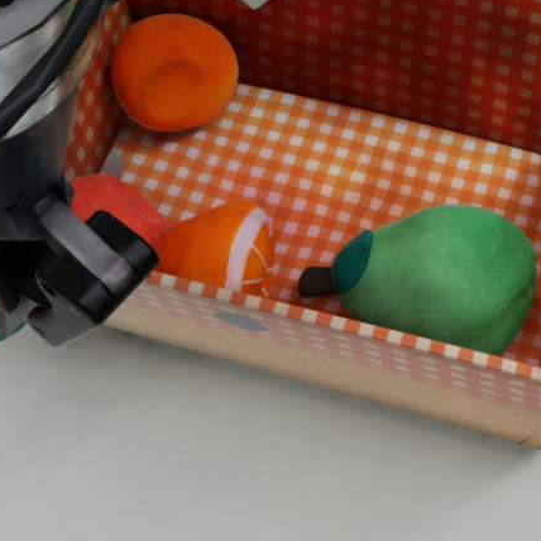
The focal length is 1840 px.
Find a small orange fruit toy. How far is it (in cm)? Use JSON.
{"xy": [164, 95], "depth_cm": 77.3}
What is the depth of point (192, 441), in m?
0.732
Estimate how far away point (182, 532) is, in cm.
71.1
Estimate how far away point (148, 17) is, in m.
0.804
